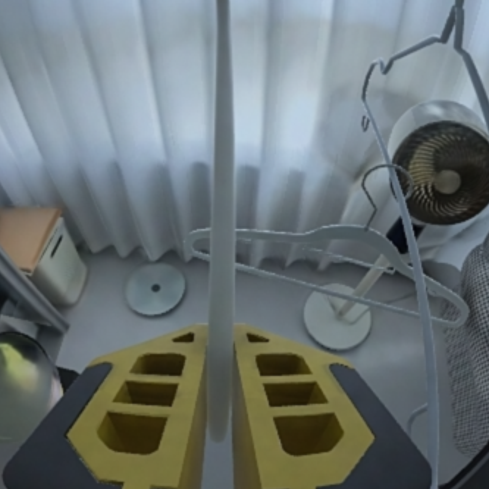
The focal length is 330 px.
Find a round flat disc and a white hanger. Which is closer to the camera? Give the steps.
Round flat disc: pixel (163, 292), depth ≈ 148.2 cm
White hanger: pixel (226, 156), depth ≈ 8.6 cm
Compare the depths: 8.6 < 148.2
Closer: white hanger
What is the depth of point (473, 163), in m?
0.47
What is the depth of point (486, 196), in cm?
50.4
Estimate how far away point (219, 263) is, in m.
0.08
